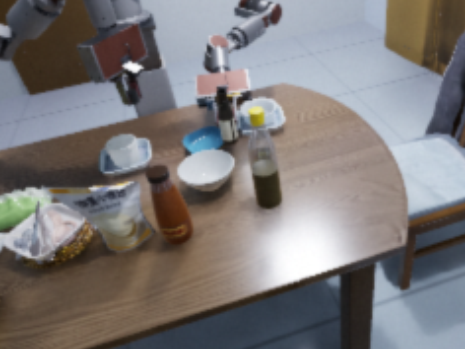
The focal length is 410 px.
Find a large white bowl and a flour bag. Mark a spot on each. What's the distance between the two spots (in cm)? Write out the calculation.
Large white bowl: at (201, 172), depth ≈ 109.3 cm
Flour bag: at (107, 202), depth ≈ 85.1 cm
Difference across the image ≈ 16.6 cm
Depth difference = 109.3 − 85.1 = 24.2 cm
Distance = √(difference across the image² + depth difference²) = √(16.6² + 24.2²) = 29.3 cm
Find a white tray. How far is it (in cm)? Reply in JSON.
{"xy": [44, 237], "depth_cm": 92.8}
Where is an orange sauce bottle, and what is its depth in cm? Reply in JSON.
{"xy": [178, 215], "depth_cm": 86.9}
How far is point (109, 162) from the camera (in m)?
1.203
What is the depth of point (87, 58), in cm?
87.6
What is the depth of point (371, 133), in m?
1.184
